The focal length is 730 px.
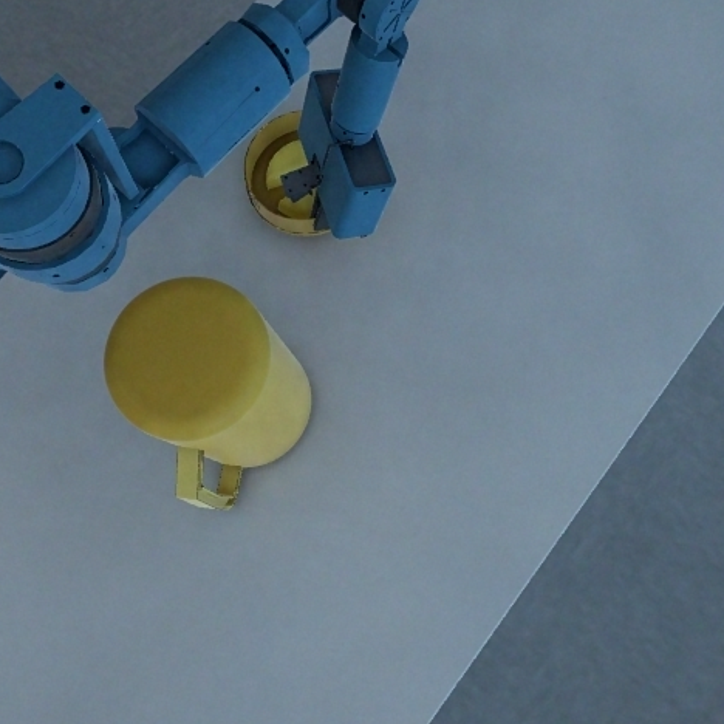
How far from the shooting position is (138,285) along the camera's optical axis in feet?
2.846

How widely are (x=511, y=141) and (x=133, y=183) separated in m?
0.544

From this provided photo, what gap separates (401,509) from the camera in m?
0.797

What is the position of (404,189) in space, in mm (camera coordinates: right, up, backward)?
(52, 210, -874)

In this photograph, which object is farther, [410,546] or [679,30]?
[679,30]

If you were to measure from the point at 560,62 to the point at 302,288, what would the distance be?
1.421 feet

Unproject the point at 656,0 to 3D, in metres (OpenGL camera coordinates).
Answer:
(0.375, 0.461, -0.909)

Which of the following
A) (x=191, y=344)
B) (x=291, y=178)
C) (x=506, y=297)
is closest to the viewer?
(x=191, y=344)

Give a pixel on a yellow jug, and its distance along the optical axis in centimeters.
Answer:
(234, 370), 57.6 centimeters

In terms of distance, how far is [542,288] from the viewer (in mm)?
839

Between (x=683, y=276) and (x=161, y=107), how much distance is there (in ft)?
2.023

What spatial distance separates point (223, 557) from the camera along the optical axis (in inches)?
31.35

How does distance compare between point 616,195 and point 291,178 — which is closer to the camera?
point 291,178

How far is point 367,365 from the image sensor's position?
0.832 m

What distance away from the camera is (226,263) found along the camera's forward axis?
867mm

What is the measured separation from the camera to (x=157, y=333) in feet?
1.923

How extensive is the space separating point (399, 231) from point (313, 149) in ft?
0.588

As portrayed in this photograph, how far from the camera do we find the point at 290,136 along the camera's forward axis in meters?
0.876
